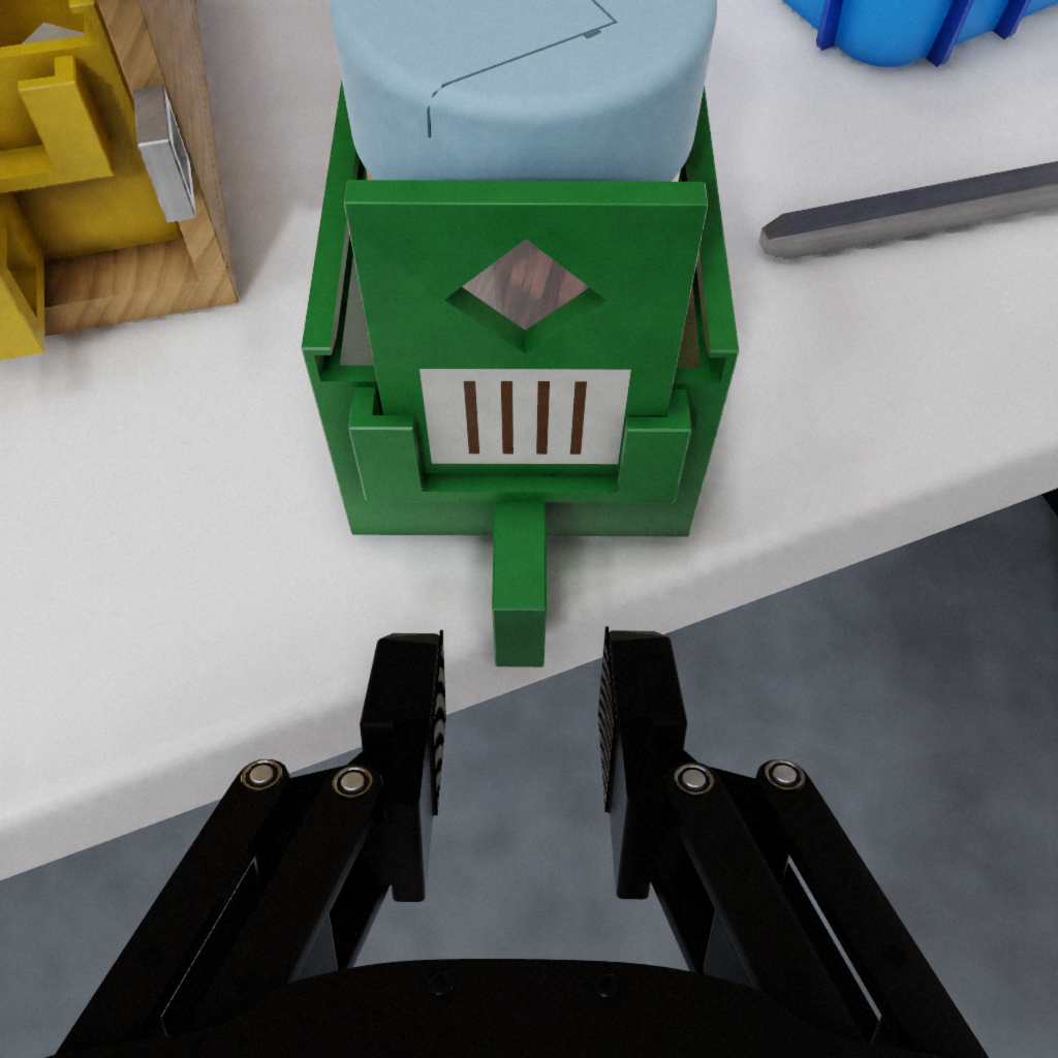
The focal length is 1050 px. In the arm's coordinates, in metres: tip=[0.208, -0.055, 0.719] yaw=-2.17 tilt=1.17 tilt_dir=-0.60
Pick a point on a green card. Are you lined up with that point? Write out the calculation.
Green card: at (488, 400)
Spot straight below the gripper: (521, 1053)
Offset right in the image ≈ -0.005 m
Offset up in the image ≈ 0.029 m
Image right, in the arm's axes = (cos(yaw), sin(yaw)) = (cos(-2.17), sin(-2.17)) = (-0.564, -0.826)
Image up, in the arm's axes = (-sin(yaw), cos(yaw)) = (0.826, -0.564)
Move = offset right * image right + offset up * image up = -0.005 * (-0.564, -0.826) + 0.029 * (0.826, -0.564) = (0.027, -0.012) m
Target = tip + move = (0.208, -0.055) + (0.027, -0.012) = (0.235, -0.067) m
Distance to move = sqrt(0.027^2 + (-0.012)^2) = 0.030 m
Lined up (within 0.02 m)? 0.030 >= 0.02, so no
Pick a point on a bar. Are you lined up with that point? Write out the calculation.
Bar: at (773, 240)
Spot straight below the gripper: (521, 1053)
Offset right in the image ≈ 0.051 m
Offset up in the image ≈ 0.103 m
Image right, in the arm's axes = (cos(yaw), sin(yaw)) = (cos(-2.17), sin(-2.17)) = (-0.564, -0.826)
Image up, in the arm's axes = (-sin(yaw), cos(yaw)) = (0.826, -0.564)
Move = offset right * image right + offset up * image up = 0.051 * (-0.564, -0.826) + 0.103 * (0.826, -0.564) = (0.056, -0.100) m
Target = tip + move = (0.208, -0.055) + (0.056, -0.100) = (0.264, -0.155) m
Distance to move = sqrt(0.056^2 + (-0.100)^2) = 0.115 m
Lined up (within 0.02 m)? 0.115 >= 0.02, so no
